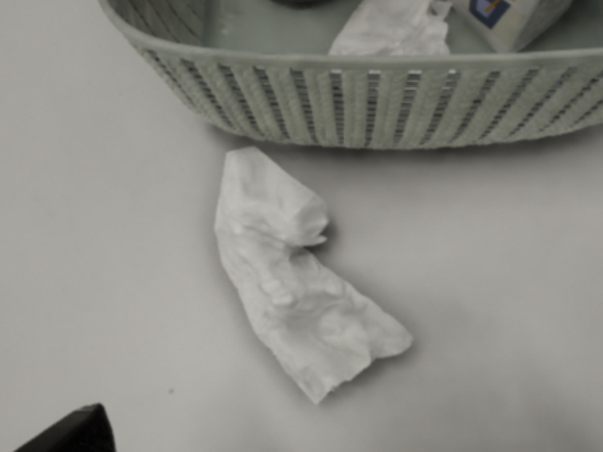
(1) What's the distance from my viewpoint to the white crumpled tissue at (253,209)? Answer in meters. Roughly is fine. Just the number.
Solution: 0.22
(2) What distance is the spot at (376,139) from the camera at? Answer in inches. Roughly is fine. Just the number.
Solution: 9
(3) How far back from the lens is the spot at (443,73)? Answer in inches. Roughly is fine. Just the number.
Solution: 7
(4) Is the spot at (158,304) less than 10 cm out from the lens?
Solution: No
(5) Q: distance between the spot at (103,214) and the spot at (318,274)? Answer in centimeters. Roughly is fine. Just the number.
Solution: 10
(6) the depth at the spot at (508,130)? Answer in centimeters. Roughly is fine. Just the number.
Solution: 22
